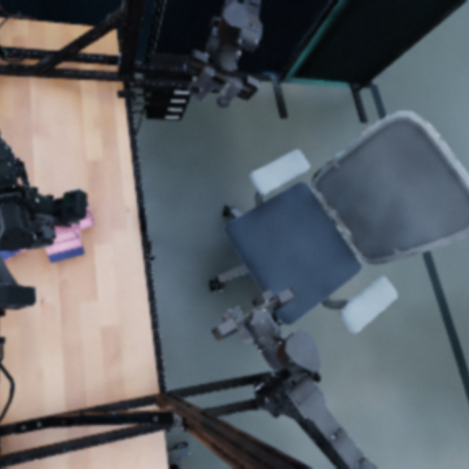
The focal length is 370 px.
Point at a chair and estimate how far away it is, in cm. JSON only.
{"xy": [285, 245], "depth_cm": 159.2}
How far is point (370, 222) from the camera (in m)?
1.519
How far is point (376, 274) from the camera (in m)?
2.252
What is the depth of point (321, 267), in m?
1.607
